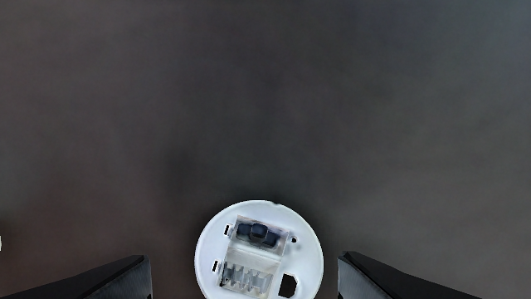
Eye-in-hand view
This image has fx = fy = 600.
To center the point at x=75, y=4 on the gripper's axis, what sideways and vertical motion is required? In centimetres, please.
4.0 to the left; 6.9 up
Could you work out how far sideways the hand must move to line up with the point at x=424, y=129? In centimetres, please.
4.5 to the right
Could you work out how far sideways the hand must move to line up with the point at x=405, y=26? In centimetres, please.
3.7 to the right
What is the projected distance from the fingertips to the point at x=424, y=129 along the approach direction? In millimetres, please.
11
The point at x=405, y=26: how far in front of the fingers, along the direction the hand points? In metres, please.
0.006
